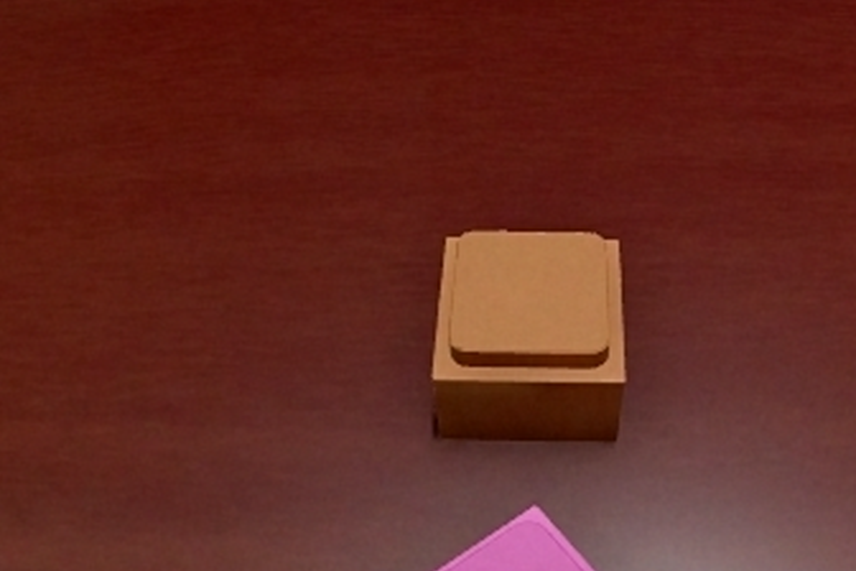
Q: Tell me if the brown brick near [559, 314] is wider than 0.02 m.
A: Yes
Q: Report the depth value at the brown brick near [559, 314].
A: That's 0.161 m.
